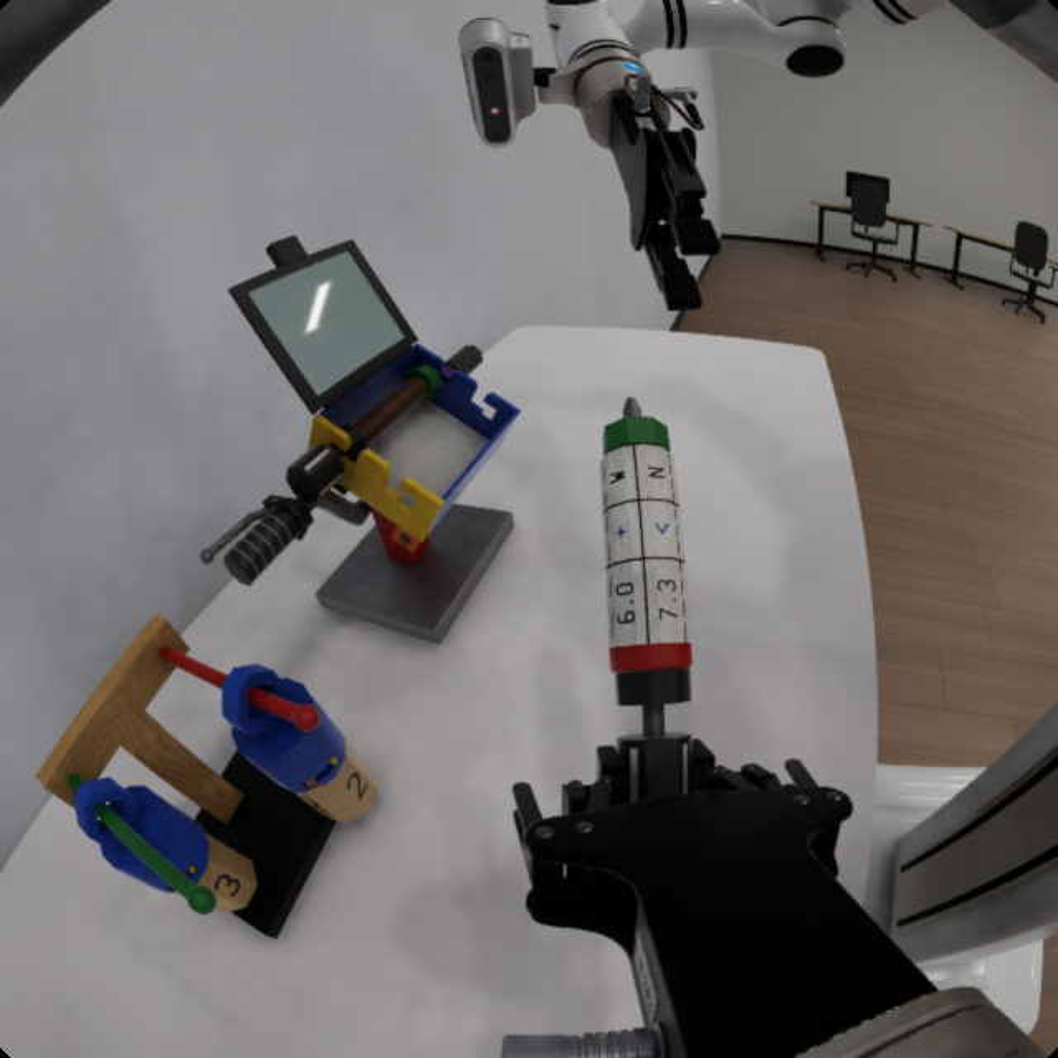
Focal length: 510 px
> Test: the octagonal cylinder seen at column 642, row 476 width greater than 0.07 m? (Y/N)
N
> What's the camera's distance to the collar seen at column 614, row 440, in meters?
about 0.197 m
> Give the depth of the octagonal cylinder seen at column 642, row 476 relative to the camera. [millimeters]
about 185 mm
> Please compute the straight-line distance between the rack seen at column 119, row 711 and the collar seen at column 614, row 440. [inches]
about 11.1 in
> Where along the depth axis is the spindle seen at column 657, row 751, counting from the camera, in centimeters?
about 15.7 cm
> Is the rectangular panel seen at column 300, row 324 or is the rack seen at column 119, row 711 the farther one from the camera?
the rectangular panel
